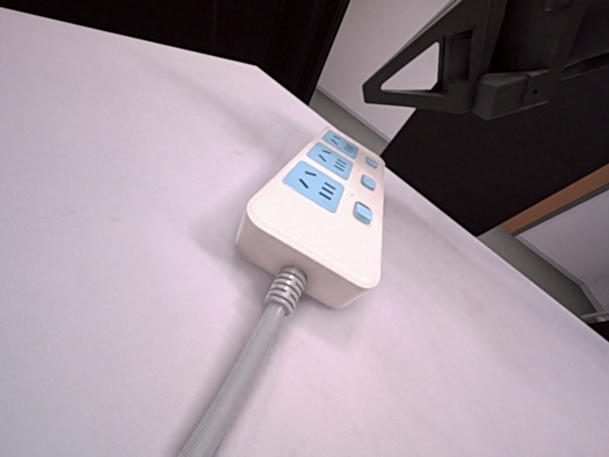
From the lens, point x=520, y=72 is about 11.8 centimeters away.
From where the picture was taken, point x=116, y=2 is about 70.5 centimeters away.
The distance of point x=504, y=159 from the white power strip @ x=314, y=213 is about 72.0 centimeters.
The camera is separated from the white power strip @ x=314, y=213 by 9.7 centimeters.
